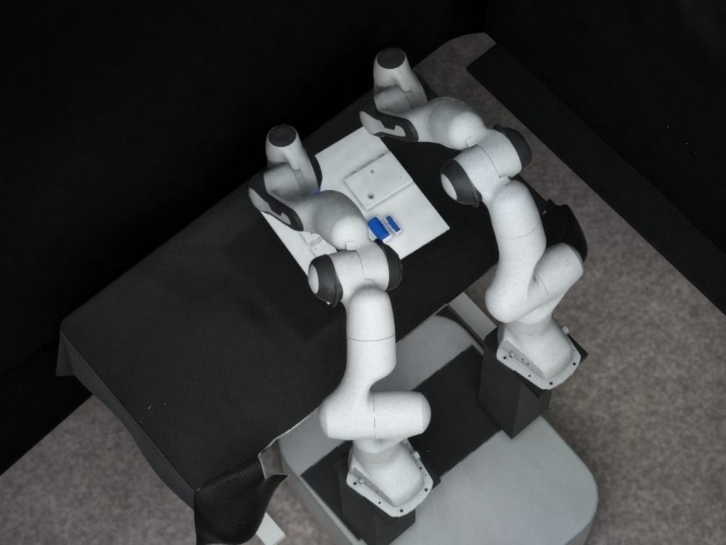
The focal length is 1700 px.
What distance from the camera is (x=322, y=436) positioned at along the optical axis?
15.591 ft

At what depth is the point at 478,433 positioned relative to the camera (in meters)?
4.75

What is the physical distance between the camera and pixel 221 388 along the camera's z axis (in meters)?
4.28

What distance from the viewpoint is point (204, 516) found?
13.843 ft

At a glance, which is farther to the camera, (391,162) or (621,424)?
(621,424)

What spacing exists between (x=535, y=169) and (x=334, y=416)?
71.86 inches

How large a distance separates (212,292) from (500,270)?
846 mm

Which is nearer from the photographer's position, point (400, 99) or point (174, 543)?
point (400, 99)

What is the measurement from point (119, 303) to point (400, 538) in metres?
1.00

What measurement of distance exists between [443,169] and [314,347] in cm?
71.8

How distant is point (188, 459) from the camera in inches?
165.63

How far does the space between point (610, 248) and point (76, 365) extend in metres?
1.76

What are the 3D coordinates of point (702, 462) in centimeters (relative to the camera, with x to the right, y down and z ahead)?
(100.2, 55.9, 499.8)

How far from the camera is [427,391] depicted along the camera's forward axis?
480.1 cm

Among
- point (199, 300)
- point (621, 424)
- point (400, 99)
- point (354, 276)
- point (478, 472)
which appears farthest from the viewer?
point (621, 424)

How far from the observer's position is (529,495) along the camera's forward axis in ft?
15.31

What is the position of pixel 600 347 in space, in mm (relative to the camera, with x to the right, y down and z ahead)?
(721, 227, 5157)

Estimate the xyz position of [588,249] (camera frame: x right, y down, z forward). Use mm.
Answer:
(705, -72, 5295)

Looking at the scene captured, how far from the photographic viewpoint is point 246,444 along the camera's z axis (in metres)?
4.22

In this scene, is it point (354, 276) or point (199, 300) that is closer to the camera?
point (354, 276)

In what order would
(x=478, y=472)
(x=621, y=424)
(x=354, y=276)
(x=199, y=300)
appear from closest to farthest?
(x=354, y=276)
(x=199, y=300)
(x=478, y=472)
(x=621, y=424)

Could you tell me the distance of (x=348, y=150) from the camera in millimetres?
4554

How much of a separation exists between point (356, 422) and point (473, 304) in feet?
4.71
